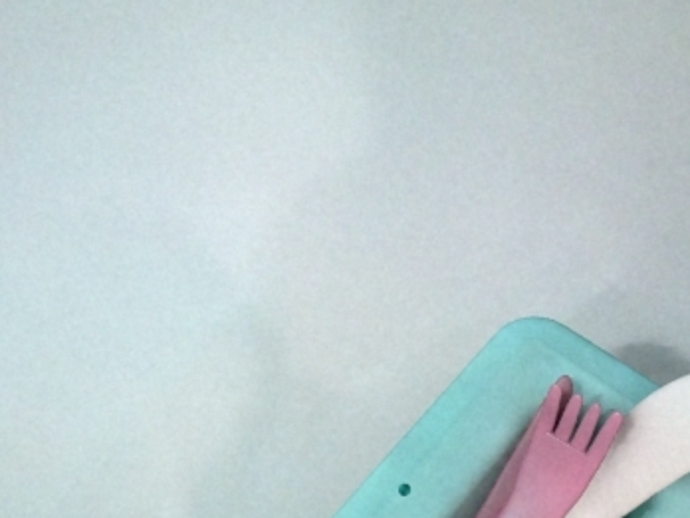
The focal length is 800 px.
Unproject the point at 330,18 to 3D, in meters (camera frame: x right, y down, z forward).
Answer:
(-0.008, -0.143, 0.483)

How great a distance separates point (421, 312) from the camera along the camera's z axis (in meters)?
0.372

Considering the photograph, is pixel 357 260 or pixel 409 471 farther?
pixel 357 260

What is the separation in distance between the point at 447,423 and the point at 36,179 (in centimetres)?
32.5

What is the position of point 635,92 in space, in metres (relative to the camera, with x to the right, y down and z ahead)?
(0.151, -0.086, 0.408)

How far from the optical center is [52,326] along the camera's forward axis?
0.415 metres

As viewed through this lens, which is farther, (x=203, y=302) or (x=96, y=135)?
(x=96, y=135)

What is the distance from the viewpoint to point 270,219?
41.8 cm

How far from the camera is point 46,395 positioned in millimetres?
395

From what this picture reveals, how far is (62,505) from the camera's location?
36.4 cm

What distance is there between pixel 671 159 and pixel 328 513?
23.2 centimetres

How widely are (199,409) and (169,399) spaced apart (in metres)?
0.016

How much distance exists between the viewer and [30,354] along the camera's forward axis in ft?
1.342

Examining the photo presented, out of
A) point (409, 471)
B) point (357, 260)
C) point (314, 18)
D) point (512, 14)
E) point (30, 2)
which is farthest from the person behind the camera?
point (30, 2)

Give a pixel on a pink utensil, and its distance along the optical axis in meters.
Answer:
[508,477], 0.229 meters

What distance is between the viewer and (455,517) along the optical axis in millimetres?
223

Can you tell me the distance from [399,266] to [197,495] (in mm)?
138

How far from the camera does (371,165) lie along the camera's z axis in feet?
1.382
